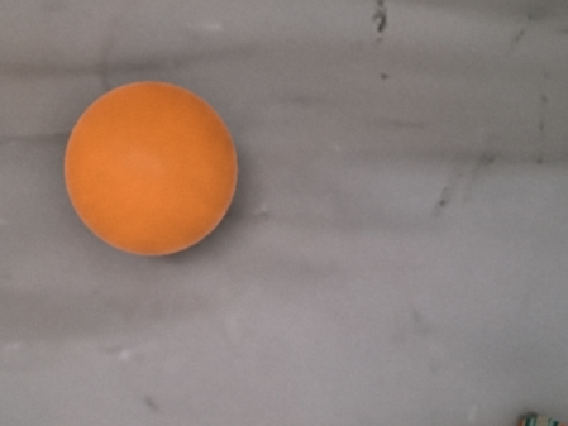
The orange ping pong ball @ <153, 166> has a depth from the camera of 14.4 cm.
The surface at <61, 109> has a depth from the camera of 18.0 cm.
The surface at <139, 12> has a depth from the camera of 19.4 cm.
